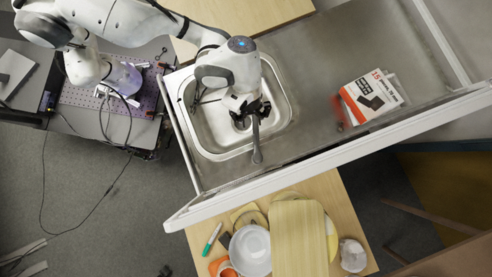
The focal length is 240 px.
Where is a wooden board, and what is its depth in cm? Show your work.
Position in the image: (296, 255)
Edge pixels: (270, 249), (326, 245)
Size in the image = sqrt((326 - 270)**2 + (249 - 245)**2) = 56 px
True size ~ 15.1 cm
Distance from the camera = focal length * true size / size in the image = 240 * 15.1 / 56 = 64.7 cm
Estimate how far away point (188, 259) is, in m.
1.812
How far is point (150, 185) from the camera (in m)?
1.911
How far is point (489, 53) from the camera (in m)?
0.842
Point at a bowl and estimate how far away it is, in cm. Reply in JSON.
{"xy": [255, 250], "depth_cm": 90.8}
